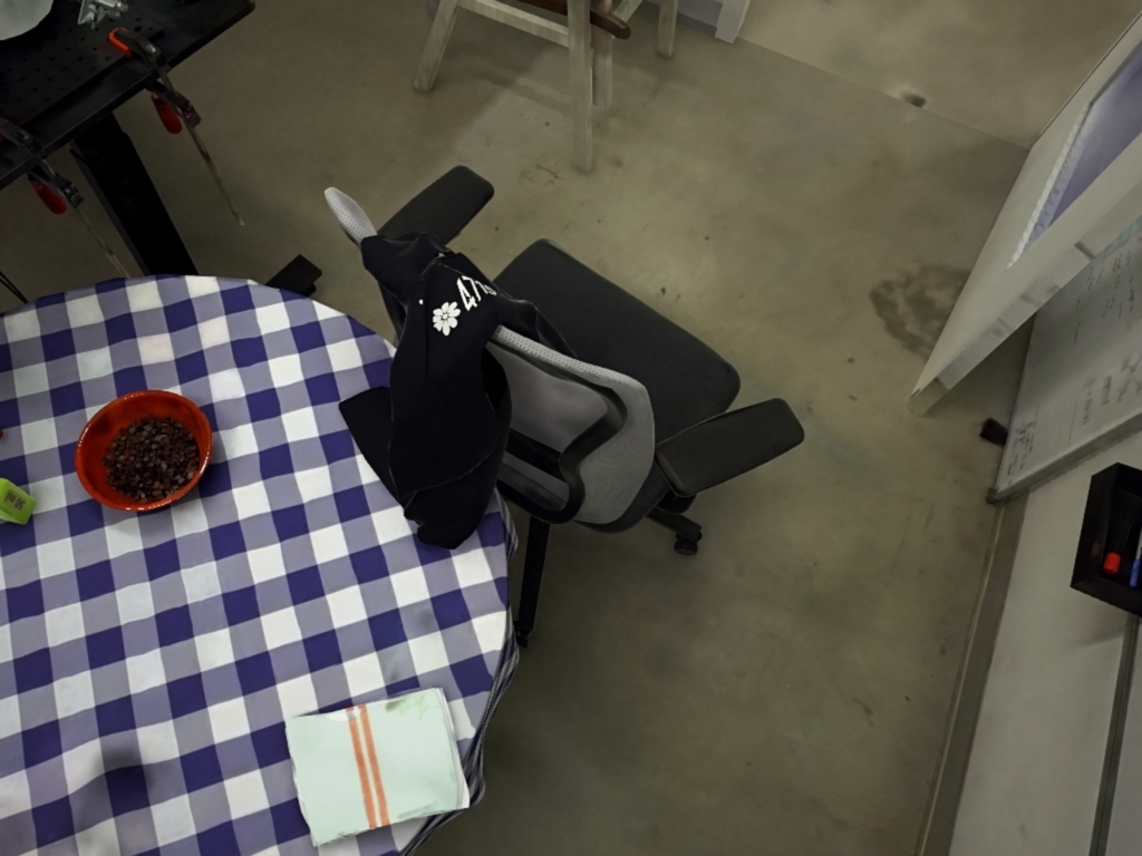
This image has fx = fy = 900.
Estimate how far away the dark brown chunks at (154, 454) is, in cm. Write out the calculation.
Real size ≈ 11.0 cm
Endpoints: (119, 490), (182, 427)
Apparent size = √((182 - 119)² + (490 - 427)²) = 89 px
Depth = focal length × real size / apparent size = 900 × 11.0 / 89 = 111.2 cm
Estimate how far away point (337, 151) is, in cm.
233.2
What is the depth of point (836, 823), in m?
1.778
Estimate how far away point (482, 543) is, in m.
1.178
